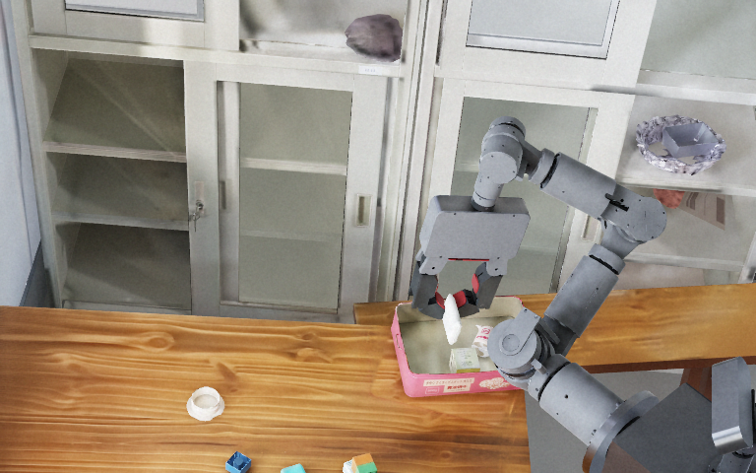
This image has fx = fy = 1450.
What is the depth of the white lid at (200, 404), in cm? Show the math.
Actual size ≈ 6.6 cm
Opposite edges: (187, 404), (224, 404)
Size in the image = 224 - 187 = 37 px
Distance from the camera = focal length * actual size / size in the image = 1450 * 6.6 / 37 = 258.6 cm
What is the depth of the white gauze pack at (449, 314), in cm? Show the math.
Actual size ≈ 7.8 cm
Opposite edges: (446, 299), (456, 340)
Size in the image = sqrt((456 - 446)^2 + (340 - 299)^2) = 42 px
Distance from the camera = focal length * actual size / size in the image = 1450 * 7.8 / 42 = 269.3 cm
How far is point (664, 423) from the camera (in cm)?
222.0
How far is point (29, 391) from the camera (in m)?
2.600
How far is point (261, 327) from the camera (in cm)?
275.0
